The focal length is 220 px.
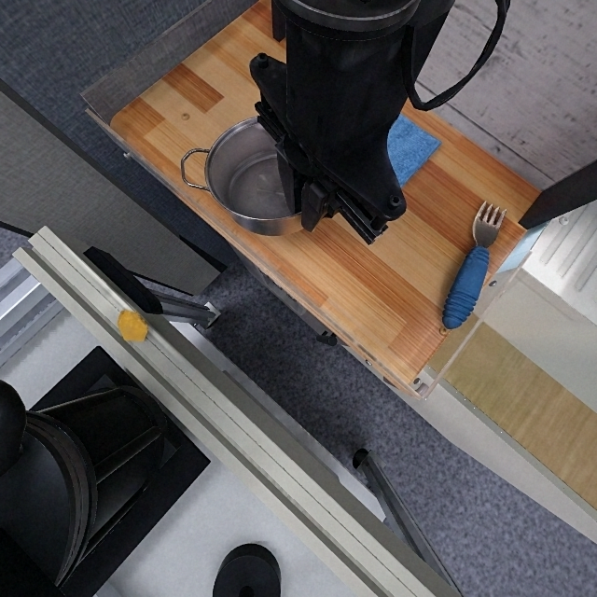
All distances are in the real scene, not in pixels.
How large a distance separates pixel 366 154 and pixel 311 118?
0.093 ft

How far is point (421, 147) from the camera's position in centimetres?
22.6

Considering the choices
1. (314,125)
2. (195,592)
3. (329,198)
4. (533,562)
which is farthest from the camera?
(533,562)

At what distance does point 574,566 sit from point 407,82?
50.43 inches

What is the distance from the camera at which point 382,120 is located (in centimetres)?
9.4

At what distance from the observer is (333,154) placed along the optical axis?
90 mm

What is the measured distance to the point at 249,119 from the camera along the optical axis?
0.17m

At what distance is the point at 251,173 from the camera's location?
193mm

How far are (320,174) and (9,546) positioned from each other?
211mm

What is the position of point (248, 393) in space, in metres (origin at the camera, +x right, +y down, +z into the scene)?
(-0.114, 0.217, 0.499)

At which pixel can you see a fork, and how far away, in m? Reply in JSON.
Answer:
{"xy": [463, 286], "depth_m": 0.194}

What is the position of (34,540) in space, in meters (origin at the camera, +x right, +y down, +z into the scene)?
(-0.115, 0.105, 0.095)

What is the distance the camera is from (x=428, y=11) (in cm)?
6.2

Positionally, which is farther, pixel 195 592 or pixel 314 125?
pixel 195 592

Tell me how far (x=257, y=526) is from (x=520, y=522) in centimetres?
94.3

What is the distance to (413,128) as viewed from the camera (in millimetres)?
229

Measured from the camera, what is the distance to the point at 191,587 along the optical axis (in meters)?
0.20
